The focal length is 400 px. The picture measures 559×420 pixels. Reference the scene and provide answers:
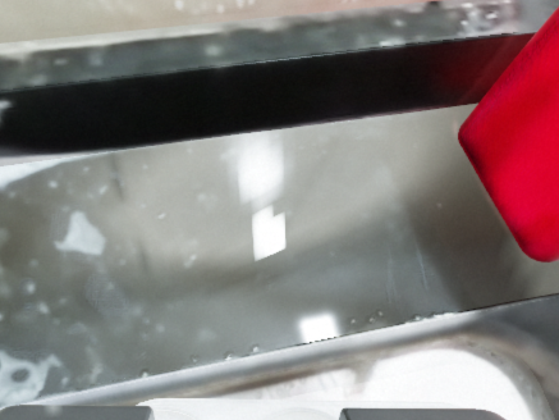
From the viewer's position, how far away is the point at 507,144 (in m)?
0.24

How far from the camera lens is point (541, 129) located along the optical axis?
222 mm

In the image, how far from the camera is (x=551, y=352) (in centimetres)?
33.7

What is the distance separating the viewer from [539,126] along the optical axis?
22.2 centimetres

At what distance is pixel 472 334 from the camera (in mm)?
347

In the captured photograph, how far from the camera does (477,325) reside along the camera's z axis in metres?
0.34

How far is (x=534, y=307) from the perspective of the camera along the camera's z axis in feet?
1.03

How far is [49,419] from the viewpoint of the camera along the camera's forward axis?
0.04 meters
